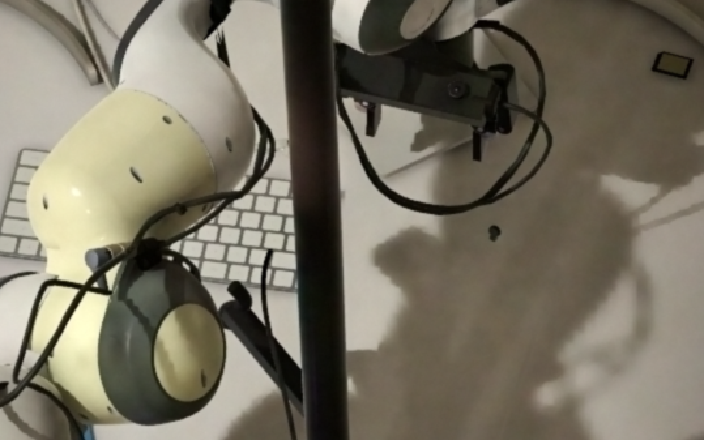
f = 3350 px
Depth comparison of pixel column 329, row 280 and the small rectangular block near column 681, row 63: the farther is the small rectangular block near column 681, row 63.
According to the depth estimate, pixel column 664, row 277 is 2.81 m from the camera.
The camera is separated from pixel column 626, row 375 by 2.75 m.
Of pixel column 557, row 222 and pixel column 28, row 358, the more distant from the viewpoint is pixel column 557, row 222.
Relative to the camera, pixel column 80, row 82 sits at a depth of 2.95 m.
